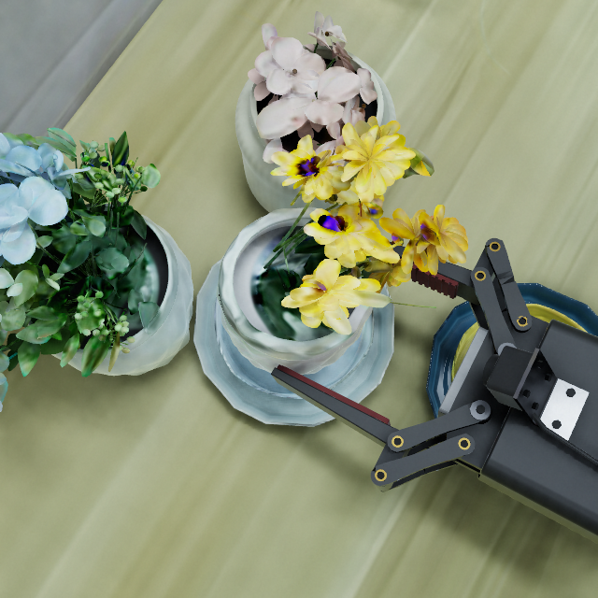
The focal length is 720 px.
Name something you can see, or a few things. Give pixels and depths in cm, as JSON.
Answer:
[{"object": "white pot", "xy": [312, 315], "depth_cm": 34.2}]

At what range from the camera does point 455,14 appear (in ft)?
1.882

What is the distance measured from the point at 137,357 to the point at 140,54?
0.261 metres

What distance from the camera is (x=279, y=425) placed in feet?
1.609

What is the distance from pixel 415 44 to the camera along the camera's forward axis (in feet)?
1.857

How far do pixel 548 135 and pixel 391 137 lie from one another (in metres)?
0.273

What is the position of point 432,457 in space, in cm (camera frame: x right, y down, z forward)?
(6.9, 8.2, 37.0)

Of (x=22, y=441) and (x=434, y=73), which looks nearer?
(x=22, y=441)

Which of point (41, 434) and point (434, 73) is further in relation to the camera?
point (434, 73)

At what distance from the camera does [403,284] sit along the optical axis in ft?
1.698

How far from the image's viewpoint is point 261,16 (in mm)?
569

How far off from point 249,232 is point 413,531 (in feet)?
0.755

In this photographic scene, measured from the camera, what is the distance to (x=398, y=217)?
13.97 inches

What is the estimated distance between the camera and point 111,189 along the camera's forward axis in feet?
1.250

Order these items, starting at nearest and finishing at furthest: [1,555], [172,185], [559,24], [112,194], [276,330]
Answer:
1. [112,194]
2. [276,330]
3. [1,555]
4. [172,185]
5. [559,24]

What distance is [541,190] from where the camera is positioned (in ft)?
1.766

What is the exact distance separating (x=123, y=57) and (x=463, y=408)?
14.83 inches

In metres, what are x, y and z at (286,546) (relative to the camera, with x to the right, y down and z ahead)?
(-0.008, 0.162, 0.471)
